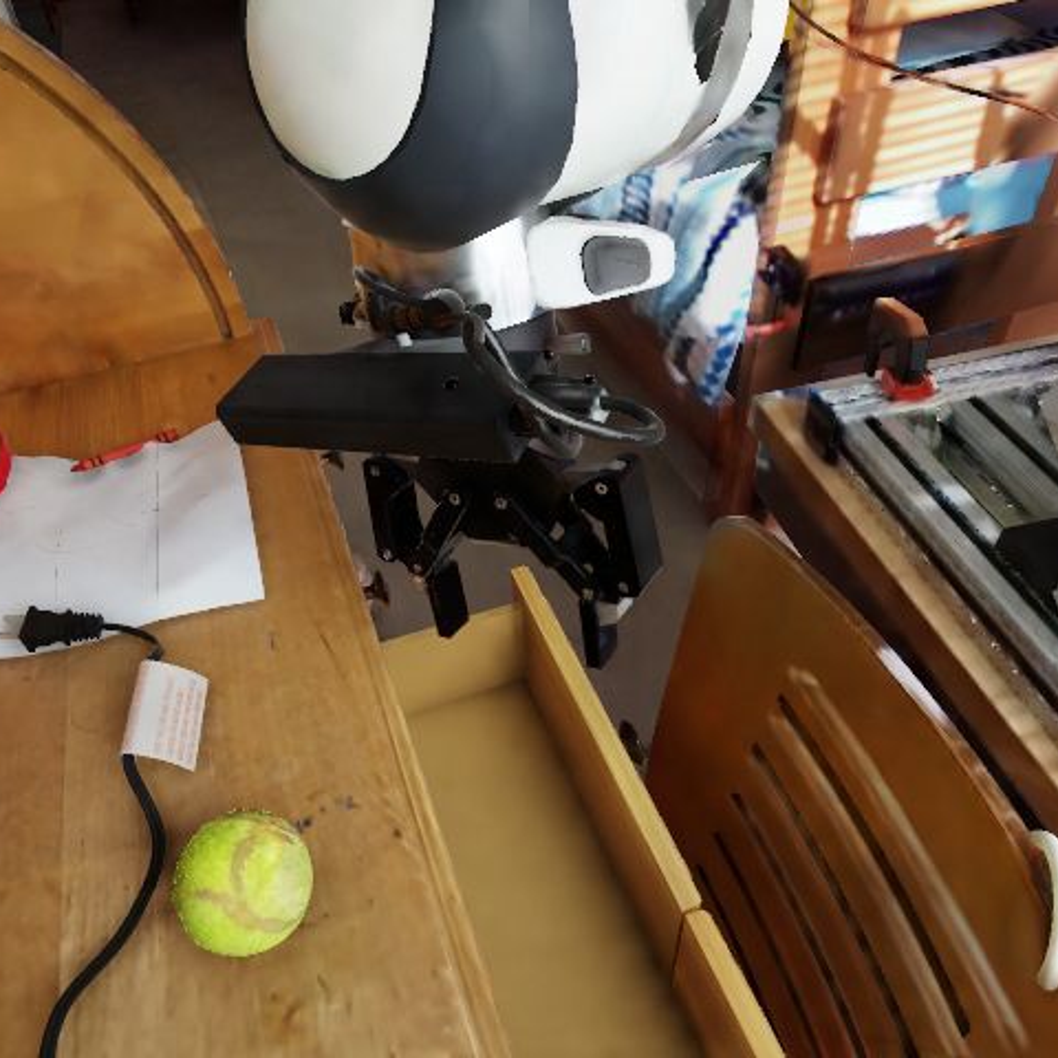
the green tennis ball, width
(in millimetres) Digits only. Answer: 61
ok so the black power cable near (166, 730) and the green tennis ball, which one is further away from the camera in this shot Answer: black power cable
